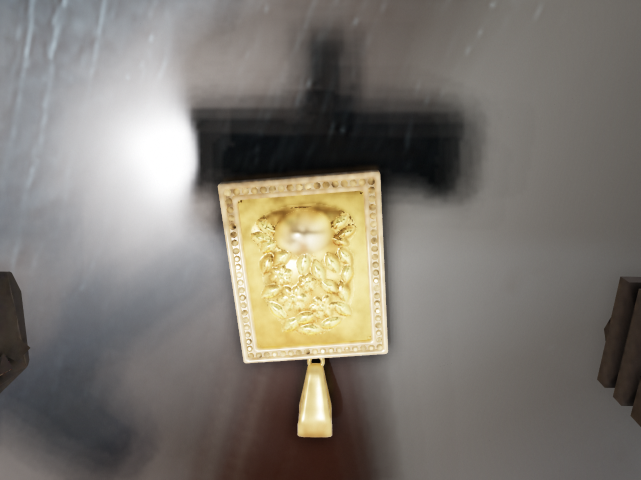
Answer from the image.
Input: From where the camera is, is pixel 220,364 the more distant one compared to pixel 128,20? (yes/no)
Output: Yes.
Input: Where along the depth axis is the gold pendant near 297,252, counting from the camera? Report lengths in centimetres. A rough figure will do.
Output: 12
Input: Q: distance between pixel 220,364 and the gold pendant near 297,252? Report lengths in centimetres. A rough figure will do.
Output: 4
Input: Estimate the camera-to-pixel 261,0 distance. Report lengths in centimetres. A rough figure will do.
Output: 11
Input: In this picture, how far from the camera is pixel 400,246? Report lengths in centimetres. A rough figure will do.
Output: 12
